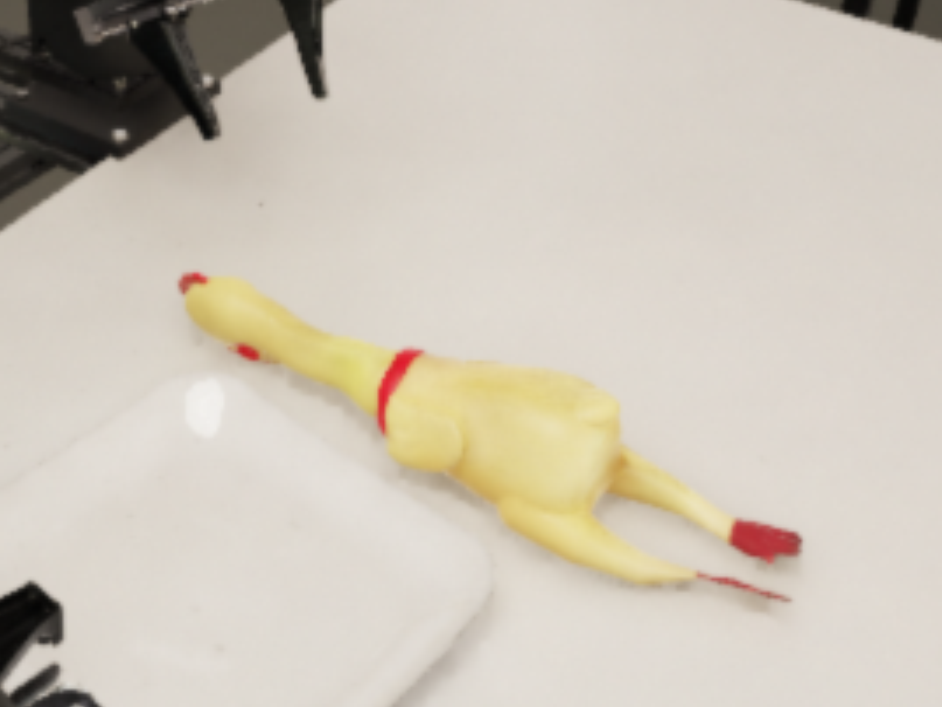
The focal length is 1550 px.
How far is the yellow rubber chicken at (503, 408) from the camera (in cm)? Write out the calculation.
Physical span ≈ 7.0 cm
Edge pixels: (459, 482), (528, 367)
Apparent span = √((528 − 459)² + (482 − 367)²) = 134 px
Depth = focal length × physical span ÷ apparent span = 1550 × 7.0 ÷ 134 = 81.0 cm
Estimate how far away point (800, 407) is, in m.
0.909
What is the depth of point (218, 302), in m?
0.894
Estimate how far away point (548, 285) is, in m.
1.001
